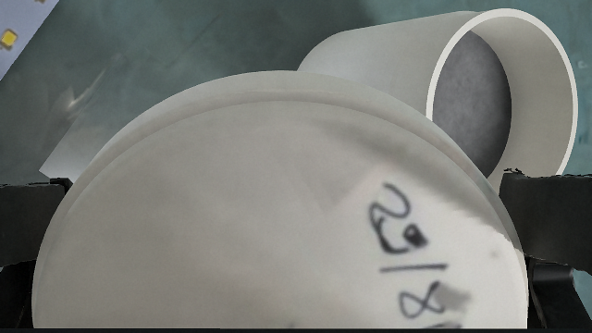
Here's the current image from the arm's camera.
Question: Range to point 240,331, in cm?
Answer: Somewhere near 2.1cm.

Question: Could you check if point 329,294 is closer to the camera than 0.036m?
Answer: nope

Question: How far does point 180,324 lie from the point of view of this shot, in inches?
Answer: The camera is 3.3in from point 180,324.

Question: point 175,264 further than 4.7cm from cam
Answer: yep

